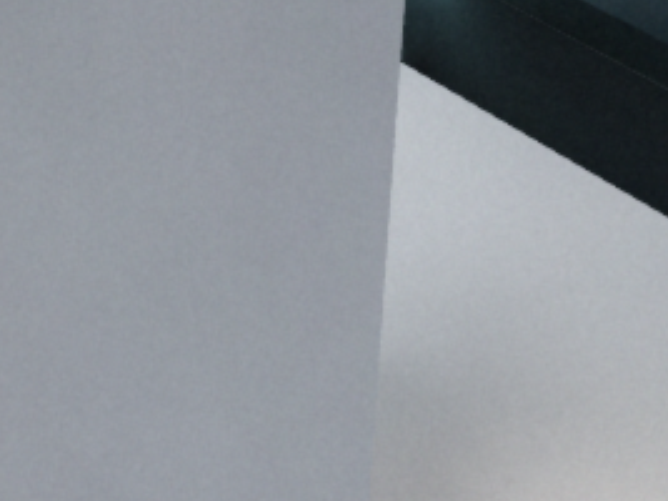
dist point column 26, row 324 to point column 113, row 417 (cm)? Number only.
5.4
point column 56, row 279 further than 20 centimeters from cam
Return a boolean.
true
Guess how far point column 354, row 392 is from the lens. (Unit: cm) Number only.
59.8
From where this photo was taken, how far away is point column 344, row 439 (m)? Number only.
0.607
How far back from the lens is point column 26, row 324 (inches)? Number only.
18.6
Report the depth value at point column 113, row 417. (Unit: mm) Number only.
516
